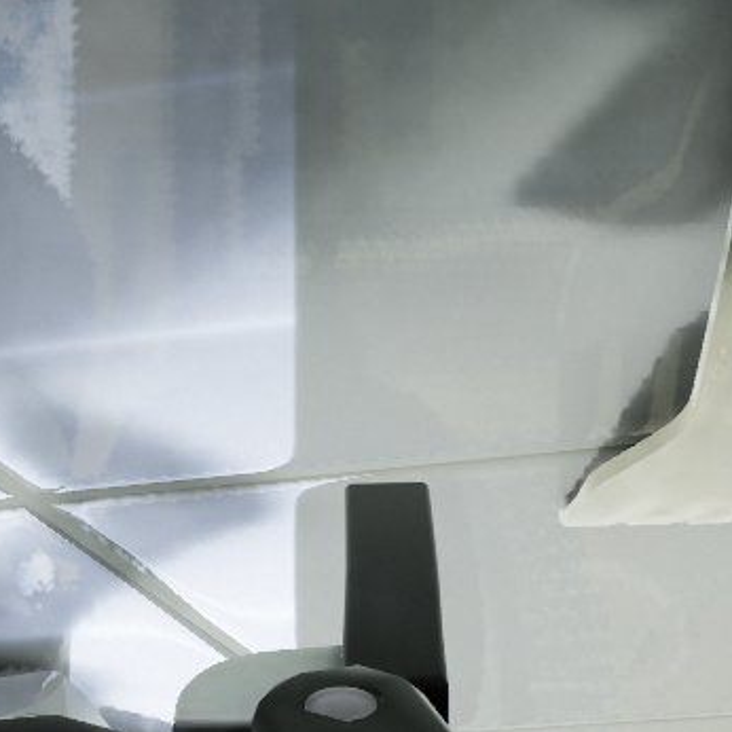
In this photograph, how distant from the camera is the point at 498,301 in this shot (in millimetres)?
183

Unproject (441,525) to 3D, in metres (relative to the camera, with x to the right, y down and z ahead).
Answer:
(0.010, 0.020, 0.247)

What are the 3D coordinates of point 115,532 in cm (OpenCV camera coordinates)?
(-3.2, 2.1, 24.8)

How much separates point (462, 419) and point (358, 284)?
3.7cm

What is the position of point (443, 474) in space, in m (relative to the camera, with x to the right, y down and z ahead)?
(0.009, 0.013, 0.229)

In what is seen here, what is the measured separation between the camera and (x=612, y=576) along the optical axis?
10.62 inches

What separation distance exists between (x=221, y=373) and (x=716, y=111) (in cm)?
6.6

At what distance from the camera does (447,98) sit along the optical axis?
0.149 meters

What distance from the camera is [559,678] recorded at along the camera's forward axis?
12.88 inches

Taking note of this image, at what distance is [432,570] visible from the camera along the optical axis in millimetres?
147

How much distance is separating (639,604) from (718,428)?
11.1 cm

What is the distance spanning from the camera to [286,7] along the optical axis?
0.449 feet

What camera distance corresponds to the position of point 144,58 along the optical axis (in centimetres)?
14.3

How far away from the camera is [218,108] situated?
150 millimetres

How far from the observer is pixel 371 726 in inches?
4.69
